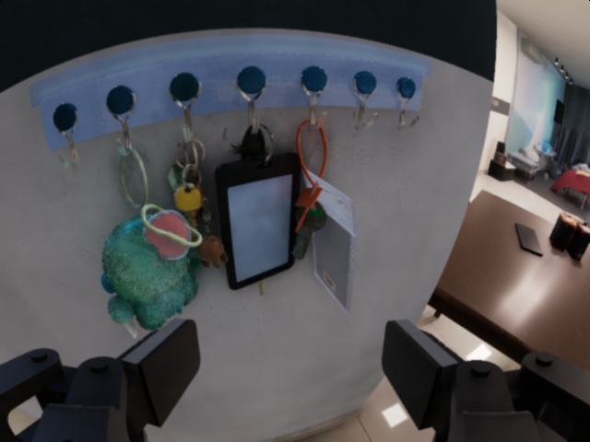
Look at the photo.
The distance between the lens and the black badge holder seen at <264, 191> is 18.1 cm.
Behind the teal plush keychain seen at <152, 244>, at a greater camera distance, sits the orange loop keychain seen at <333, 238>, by 5.8 cm.
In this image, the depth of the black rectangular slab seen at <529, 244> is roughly 50.8 cm.
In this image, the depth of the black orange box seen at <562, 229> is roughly 46.3 cm.
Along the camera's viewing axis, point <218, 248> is 16.9 cm out.
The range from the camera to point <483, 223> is 62.9 cm.
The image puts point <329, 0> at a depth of 13.4 cm.
